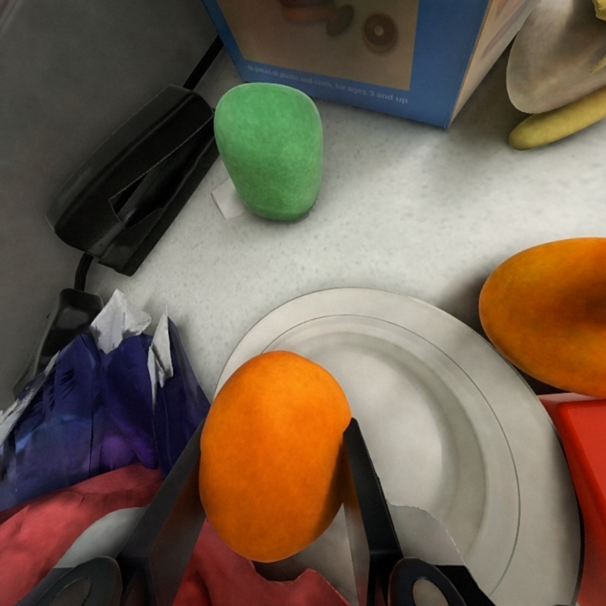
Between the orange plushie near (266, 423) and point (375, 43), the distance is 0.189 meters.
Measured from the camera, the black elongated block near (179, 116) is 0.152 meters away.
Between point (375, 43) and point (332, 137), the more distant from the lens is point (332, 137).
From the black elongated block near (179, 116) to the green plush toy near (260, 162) it is 0.110 meters.
Straight-line distance, point (532, 55) to point (76, 499): 0.265 meters.
The green plush toy near (260, 162) sits 0.103 meters from the camera.
